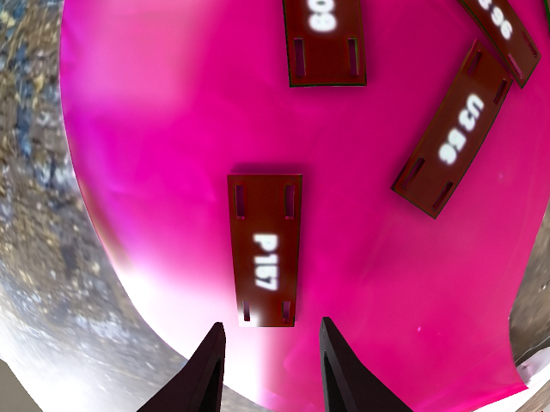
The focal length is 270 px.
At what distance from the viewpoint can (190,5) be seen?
8.1cm

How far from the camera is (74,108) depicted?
3.68 inches

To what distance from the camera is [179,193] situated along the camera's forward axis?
0.109 metres

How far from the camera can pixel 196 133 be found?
10.0 centimetres

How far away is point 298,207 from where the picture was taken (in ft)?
0.352

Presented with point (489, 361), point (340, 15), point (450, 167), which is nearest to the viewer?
point (340, 15)

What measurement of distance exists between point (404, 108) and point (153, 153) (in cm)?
10.2

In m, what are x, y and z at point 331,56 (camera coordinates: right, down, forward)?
(0.020, -0.053, 0.086)

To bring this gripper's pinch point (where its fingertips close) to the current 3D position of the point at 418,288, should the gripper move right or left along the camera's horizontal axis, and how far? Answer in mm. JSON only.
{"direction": "right", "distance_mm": 78}

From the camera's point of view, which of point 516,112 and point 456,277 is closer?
point 516,112

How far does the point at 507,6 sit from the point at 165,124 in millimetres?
166

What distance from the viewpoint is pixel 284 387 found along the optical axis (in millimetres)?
161

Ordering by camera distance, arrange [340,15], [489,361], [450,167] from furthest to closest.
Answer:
[489,361]
[450,167]
[340,15]

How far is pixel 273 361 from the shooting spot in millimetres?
149

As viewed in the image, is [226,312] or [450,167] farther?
[226,312]

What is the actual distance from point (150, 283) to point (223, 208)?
6.0 centimetres

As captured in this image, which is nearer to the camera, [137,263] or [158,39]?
[158,39]

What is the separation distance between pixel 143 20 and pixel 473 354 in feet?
0.985

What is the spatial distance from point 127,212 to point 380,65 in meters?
0.123

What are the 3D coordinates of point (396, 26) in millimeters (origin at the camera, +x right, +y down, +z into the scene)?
(47, -70, 83)

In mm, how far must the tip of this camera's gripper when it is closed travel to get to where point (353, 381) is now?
52

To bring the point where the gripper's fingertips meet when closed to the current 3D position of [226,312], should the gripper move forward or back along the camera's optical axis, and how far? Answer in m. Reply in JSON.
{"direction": "forward", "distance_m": 0.018}

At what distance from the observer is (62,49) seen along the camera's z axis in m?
0.083

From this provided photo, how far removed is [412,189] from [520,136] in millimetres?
74

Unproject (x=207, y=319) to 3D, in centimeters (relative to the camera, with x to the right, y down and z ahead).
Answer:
(-3.6, 6.1, 13.5)

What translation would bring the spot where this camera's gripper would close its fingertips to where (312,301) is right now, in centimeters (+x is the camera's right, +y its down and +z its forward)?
(2.0, -0.7, 1.5)

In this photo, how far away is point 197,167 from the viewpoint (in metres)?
0.105
